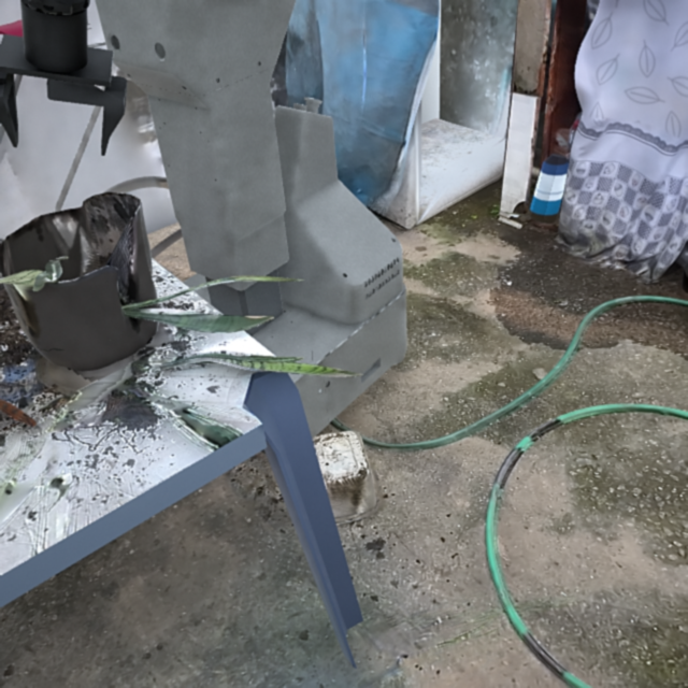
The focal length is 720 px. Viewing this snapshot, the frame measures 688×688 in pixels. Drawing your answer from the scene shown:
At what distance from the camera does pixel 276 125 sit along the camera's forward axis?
157.8 centimetres

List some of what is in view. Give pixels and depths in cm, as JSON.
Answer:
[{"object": "long snake plant leaf", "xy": [242, 364], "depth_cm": 94.3}, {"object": "dark plant container", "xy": [47, 267], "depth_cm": 76.8}, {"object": "green garden hose", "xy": [636, 406], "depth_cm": 168.1}]

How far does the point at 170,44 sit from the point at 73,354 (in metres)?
0.542

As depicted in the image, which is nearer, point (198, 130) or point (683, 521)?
point (198, 130)

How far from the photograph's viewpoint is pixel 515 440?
64.31 inches

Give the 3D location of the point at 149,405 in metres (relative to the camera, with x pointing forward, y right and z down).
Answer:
(0.910, -0.246, 0.078)

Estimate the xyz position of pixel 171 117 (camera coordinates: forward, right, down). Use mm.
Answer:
(1347, -323, -424)

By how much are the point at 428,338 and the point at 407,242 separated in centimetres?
53.9

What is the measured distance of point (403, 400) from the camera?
69.84 inches

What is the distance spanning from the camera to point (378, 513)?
58.72 inches

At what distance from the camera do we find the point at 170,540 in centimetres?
146.9

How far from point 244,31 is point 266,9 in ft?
0.212

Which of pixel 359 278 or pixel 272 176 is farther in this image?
pixel 359 278

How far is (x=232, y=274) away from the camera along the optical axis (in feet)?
4.883

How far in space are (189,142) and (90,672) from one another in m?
0.968

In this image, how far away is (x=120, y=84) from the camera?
0.732 m

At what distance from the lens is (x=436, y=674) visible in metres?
1.207
